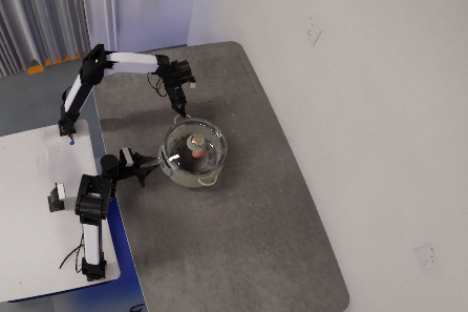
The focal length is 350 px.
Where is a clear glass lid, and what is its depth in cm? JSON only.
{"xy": [191, 148], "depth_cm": 123.5}
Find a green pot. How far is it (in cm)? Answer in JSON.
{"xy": [174, 177], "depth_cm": 127.8}
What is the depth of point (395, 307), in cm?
97.0
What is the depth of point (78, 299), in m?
1.75
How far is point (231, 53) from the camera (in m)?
1.68
